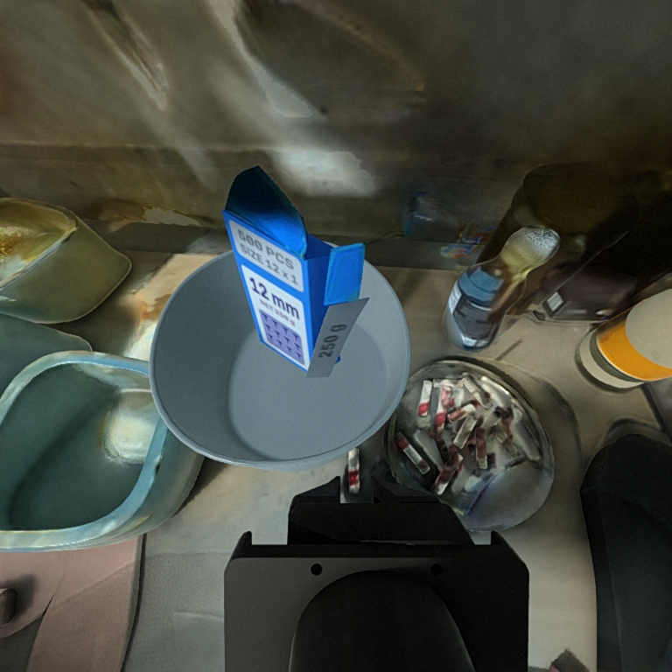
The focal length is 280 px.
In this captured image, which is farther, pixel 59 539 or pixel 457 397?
pixel 457 397

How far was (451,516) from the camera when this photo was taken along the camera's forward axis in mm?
112

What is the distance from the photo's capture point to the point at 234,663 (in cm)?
9.4

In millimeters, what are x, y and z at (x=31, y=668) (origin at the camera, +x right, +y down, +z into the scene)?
(-171, 187, 158)

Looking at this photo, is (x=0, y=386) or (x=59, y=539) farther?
(x=0, y=386)

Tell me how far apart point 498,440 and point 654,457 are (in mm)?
103

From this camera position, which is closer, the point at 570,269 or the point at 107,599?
the point at 107,599

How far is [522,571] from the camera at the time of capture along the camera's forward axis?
93 mm

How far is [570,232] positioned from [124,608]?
1.190ft

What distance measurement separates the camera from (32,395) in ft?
0.565

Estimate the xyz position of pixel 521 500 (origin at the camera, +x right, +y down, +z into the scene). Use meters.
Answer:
(0.125, 0.111, 0.189)

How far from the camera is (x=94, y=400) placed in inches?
8.02

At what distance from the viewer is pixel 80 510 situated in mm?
173

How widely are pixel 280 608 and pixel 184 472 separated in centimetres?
11.3

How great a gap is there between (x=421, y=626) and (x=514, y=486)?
15.9cm

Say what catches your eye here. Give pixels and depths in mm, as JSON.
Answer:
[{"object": "stubs", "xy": [455, 460], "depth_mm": 196}, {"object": "bottle", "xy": [503, 278], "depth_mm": 186}]

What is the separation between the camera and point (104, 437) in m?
0.195

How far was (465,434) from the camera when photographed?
204 millimetres
